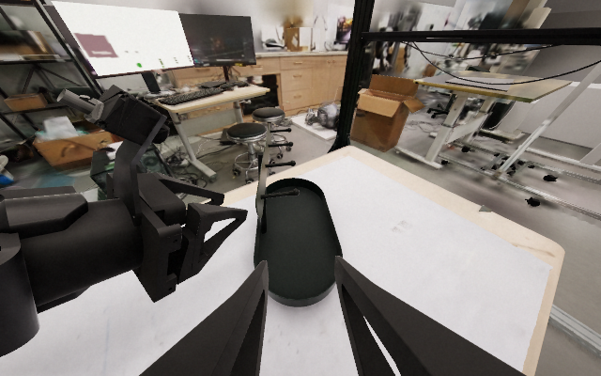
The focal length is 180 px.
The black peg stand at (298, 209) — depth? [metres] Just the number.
0.427
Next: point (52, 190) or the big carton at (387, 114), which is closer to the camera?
point (52, 190)
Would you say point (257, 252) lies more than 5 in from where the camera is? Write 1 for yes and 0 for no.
1
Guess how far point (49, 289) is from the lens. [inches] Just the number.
3.8
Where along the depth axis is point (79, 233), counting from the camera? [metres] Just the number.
0.104
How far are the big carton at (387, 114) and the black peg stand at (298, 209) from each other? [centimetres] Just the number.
169.5
